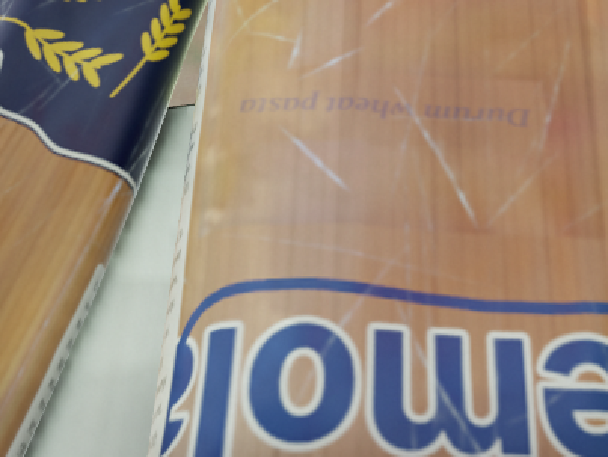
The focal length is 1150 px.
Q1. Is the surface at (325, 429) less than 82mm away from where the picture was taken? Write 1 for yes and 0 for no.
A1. 0

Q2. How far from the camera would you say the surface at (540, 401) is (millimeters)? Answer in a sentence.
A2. It's about 130mm away.

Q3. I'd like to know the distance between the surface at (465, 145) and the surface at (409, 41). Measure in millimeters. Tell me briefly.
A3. Around 20mm, point to point.

